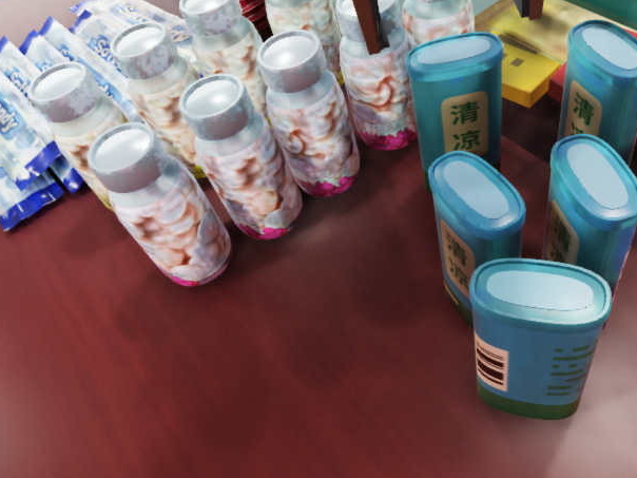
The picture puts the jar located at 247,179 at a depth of 0.266 meters.
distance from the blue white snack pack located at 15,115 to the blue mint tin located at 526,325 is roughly 0.349 meters
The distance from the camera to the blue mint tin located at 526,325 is 0.163 meters.
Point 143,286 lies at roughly 0.307 meters from the camera.
